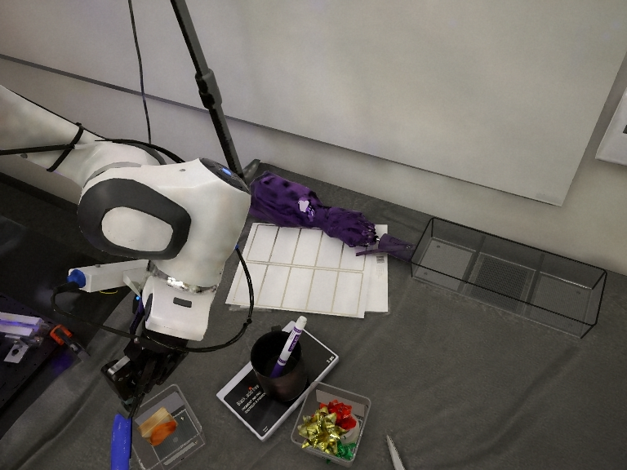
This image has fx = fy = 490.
The blue elongated strip at x=122, y=425 has a depth from the camera of 651 millimeters.
The range from the camera to the purple umbrella at x=306, y=207 is 1070 millimeters.
Of the white label sheets at x=343, y=281 and the tan block at x=153, y=425, the more remote from the camera is the white label sheets.
Comparing the gold gift bow at x=324, y=437 with the empty clear divided tray at x=454, y=274, the object at greater depth is the empty clear divided tray.
